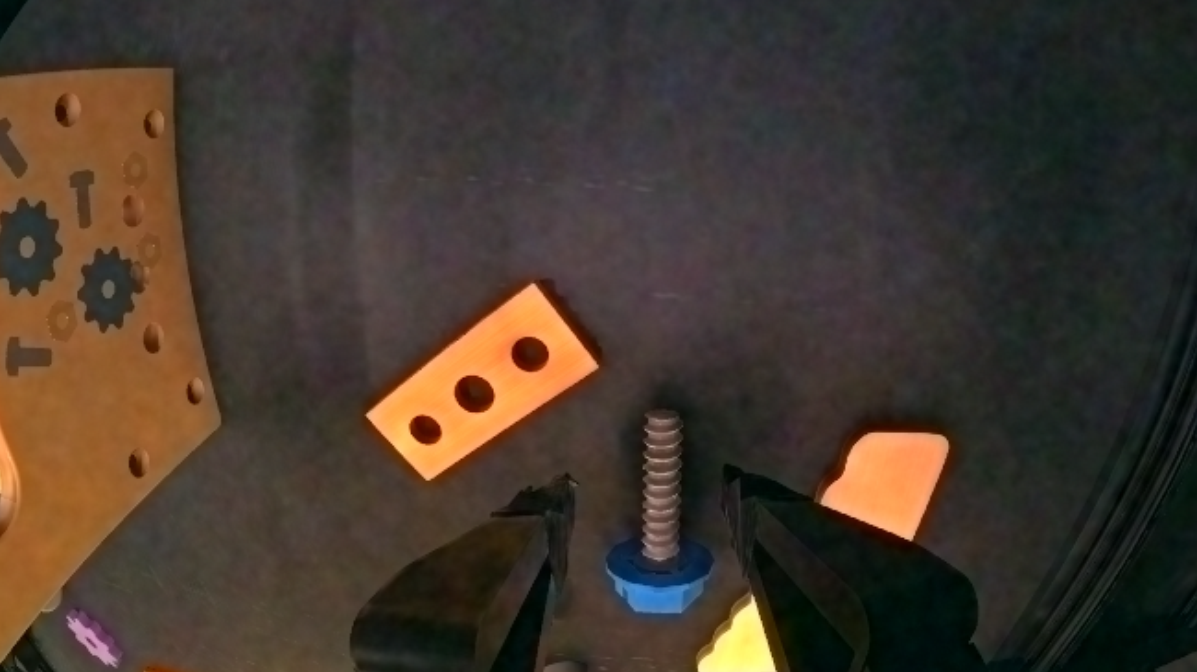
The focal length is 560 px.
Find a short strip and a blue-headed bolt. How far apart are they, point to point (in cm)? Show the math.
Short strip: at (439, 372), depth ~ 15.4 cm
Blue-headed bolt: at (654, 573), depth ~ 16.3 cm
Difference across the image ~ 8.7 cm
Depth difference = 16.3 - 15.4 = 0.9 cm
Distance = sqrt(difference across the image**2 + depth difference**2) = sqrt(8.7**2 + 0.9**2) = 8.7 cm
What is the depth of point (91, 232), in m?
0.093
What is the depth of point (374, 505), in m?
0.182
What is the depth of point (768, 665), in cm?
21.6
